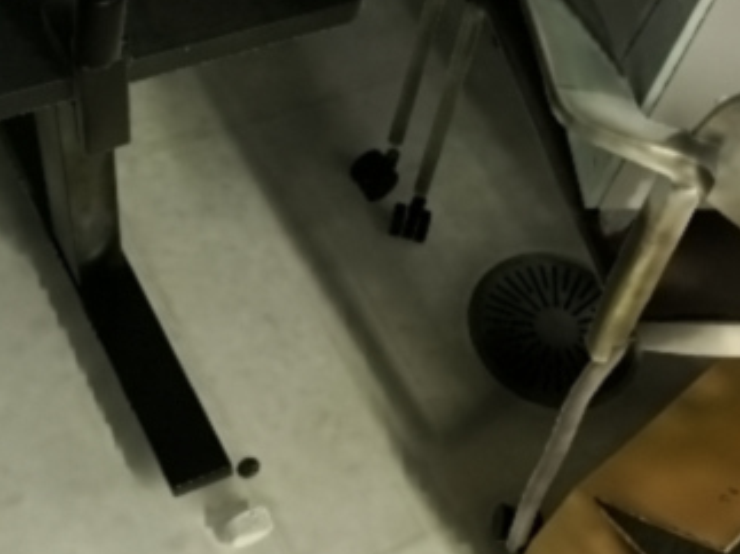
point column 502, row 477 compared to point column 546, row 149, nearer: point column 546, row 149
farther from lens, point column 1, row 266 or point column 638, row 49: point column 1, row 266
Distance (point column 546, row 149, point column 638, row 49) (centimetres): 24
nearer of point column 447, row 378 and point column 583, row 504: point column 583, row 504
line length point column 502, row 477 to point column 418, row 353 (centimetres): 18
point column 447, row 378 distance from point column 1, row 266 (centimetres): 54
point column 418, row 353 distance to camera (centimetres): 150
